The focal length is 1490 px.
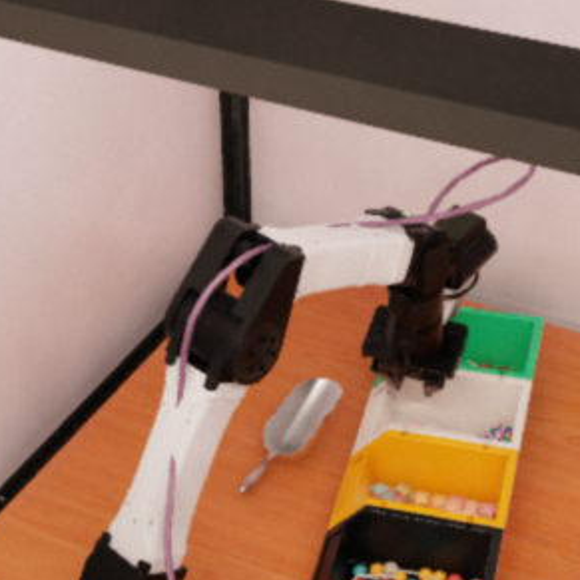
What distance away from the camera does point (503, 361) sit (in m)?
1.835

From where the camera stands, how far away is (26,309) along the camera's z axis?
1.697 m

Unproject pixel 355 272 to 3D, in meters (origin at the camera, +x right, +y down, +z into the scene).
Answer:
(0.061, -0.017, 1.397)

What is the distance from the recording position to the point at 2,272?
5.351 feet

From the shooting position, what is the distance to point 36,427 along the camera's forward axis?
1.789 meters

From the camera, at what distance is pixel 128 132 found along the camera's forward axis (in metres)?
1.800

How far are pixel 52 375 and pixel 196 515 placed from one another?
281mm

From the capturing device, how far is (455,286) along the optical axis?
61.44 inches

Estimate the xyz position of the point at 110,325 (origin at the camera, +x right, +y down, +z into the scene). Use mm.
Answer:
(-229, 46, 1890)

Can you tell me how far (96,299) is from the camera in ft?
6.033

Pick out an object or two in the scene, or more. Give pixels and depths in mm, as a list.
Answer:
- silver metal scoop (303, 413): 1738 mm
- black bin (483, 543): 1516 mm
- white bin (481, 391): 1716 mm
- orange bin (441, 465): 1632 mm

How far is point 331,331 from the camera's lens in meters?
1.906
